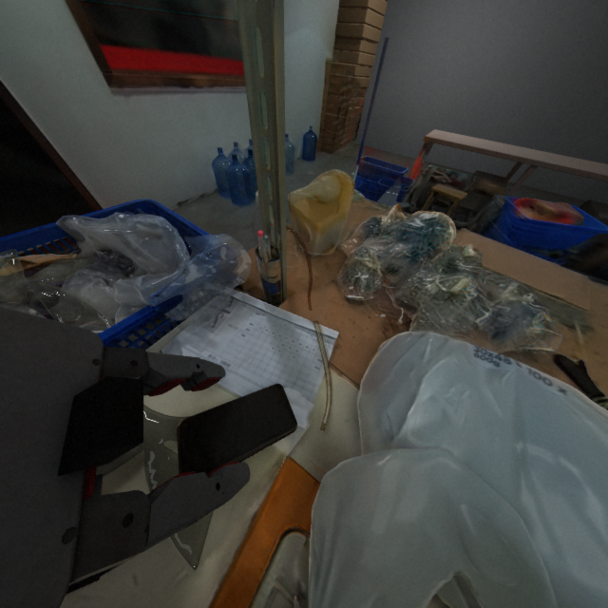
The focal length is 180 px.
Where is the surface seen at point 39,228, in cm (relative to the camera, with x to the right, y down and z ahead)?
(-61.5, -17.5, 41.7)

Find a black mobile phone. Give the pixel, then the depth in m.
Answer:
[230,431], 0.255 m

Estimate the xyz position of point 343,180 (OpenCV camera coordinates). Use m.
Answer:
(0.107, -0.338, 0.489)

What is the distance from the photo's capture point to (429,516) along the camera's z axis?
0.137 meters

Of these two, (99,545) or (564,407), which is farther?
(564,407)

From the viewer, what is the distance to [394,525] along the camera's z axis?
0.129m

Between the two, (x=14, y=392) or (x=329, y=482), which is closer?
(x=14, y=392)

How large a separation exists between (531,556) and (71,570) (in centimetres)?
29.5

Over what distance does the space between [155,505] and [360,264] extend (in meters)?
0.468

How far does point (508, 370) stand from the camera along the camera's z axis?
24.7 cm

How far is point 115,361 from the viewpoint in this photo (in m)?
0.143

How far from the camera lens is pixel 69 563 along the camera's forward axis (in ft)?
0.261

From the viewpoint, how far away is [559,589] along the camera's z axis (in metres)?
0.135

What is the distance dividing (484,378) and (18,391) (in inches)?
16.14

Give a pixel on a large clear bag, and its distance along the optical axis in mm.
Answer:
[149,252], 432 mm

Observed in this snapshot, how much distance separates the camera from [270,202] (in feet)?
0.879

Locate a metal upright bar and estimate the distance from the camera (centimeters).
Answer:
[269, 128], 20.3 centimeters

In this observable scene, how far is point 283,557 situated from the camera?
0.638 ft

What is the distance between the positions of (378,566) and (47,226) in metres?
0.806

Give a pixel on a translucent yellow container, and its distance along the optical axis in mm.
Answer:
(327, 195), 454 mm

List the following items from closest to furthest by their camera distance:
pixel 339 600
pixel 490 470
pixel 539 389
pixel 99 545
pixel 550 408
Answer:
1. pixel 99 545
2. pixel 339 600
3. pixel 490 470
4. pixel 550 408
5. pixel 539 389
